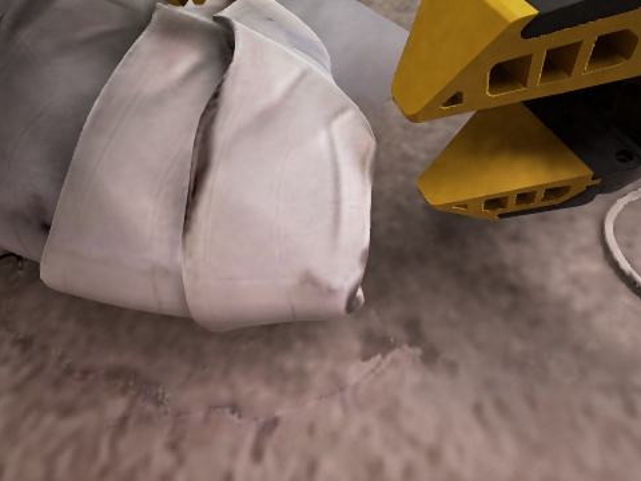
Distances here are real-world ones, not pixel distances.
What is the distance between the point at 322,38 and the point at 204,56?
197 millimetres

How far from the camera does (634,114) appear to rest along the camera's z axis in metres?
0.117

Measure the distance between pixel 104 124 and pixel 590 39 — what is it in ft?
0.456

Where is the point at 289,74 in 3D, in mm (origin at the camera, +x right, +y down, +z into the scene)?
(-11, -63, 139)

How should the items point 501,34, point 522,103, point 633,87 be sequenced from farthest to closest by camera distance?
point 522,103 → point 633,87 → point 501,34

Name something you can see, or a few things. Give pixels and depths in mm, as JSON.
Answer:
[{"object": "loose white lace", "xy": [608, 227], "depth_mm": 191}]

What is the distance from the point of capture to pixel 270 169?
0.401ft

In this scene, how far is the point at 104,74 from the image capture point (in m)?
0.153

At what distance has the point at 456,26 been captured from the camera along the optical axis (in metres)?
0.086

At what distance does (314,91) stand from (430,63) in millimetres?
60

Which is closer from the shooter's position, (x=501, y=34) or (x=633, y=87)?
(x=501, y=34)

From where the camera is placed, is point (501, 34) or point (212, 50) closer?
point (501, 34)

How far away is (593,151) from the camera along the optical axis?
128 millimetres

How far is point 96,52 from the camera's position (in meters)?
0.154

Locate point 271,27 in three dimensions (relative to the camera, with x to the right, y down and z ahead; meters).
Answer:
(-0.028, -0.127, 0.220)

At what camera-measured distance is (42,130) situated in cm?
14.7

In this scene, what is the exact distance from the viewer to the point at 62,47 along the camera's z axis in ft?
0.496

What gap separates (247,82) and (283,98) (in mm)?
13
